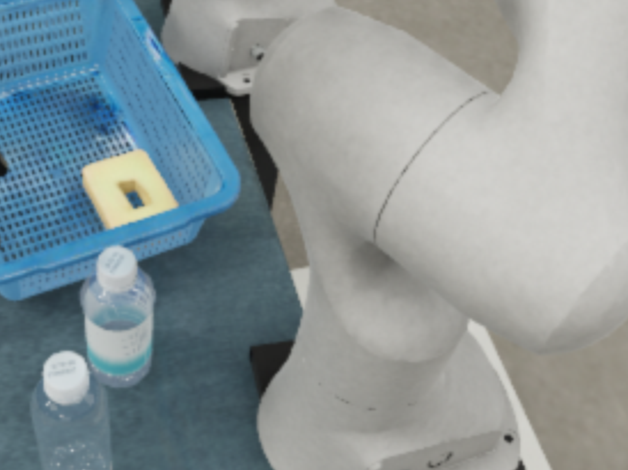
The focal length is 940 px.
[request] Range to the clear plastic bottle at (x=81, y=432) in centimeters?
[reply] Around 65.1 centimetres.
[request] For this image, determine the depth of the labelled water bottle at (x=115, y=358). (Unit: centimeters)
[reply] Around 76.8 centimetres.
[request] Tell me the distance from the camera to the point at (x=425, y=312). (Unit: centimeters)
[reply] Around 60.8 centimetres.
[request] Is the point at (x=315, y=223) at less than 30 centimetres from the camera?
[reply] No.
[request] camera to the point at (x=452, y=423) distance pls
(Unit: centimeters)
[reply] Around 73.0 centimetres.
[request] What's the depth to the point at (x=271, y=452) in centimeters?
[reply] Around 77.5 centimetres.
[request] what is distance of the point at (x=399, y=115) to the camera
(Unit: centimeters)
[reply] Around 50.3 centimetres.
